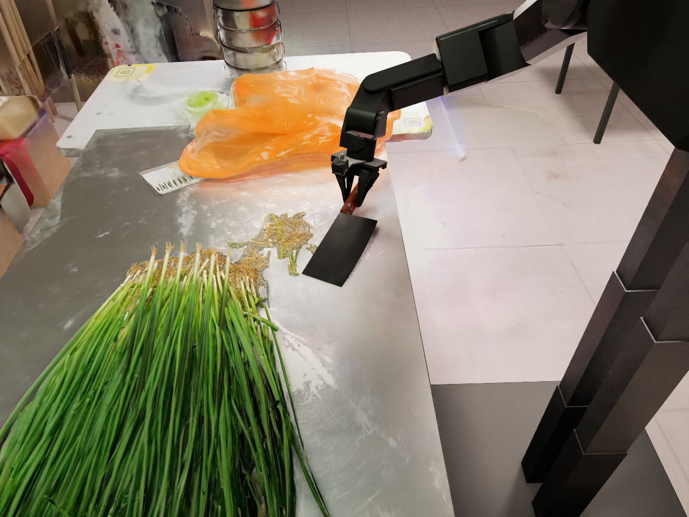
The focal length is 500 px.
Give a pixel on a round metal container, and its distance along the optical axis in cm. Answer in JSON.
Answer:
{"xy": [234, 35], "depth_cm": 158.0}

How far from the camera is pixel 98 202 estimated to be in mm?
1148

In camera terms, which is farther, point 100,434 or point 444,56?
point 444,56

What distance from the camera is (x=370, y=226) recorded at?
40.00 inches

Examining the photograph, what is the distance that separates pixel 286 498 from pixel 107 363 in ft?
1.07

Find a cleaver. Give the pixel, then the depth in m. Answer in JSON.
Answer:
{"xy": [351, 247], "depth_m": 0.985}

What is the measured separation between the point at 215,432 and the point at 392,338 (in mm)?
326

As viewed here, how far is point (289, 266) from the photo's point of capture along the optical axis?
3.176 ft

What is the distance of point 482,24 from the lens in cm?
92.8

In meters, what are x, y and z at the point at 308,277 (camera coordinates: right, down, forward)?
(-0.068, 0.035, 0.952)

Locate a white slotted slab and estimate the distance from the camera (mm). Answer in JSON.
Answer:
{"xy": [163, 175], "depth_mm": 1214}

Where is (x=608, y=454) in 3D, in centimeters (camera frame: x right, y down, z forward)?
(47.4, 35.2, 90.0)

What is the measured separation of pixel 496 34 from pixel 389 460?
0.76 meters

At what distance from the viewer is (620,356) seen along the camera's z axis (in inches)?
30.15

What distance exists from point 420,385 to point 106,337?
48.3 cm

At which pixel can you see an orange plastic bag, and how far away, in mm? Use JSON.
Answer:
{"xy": [257, 133], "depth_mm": 1267}

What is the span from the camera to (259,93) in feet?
3.91

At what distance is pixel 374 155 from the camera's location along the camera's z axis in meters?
1.25

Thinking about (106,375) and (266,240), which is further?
(266,240)

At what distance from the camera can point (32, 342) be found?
0.86 meters

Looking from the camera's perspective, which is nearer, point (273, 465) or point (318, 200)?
point (273, 465)
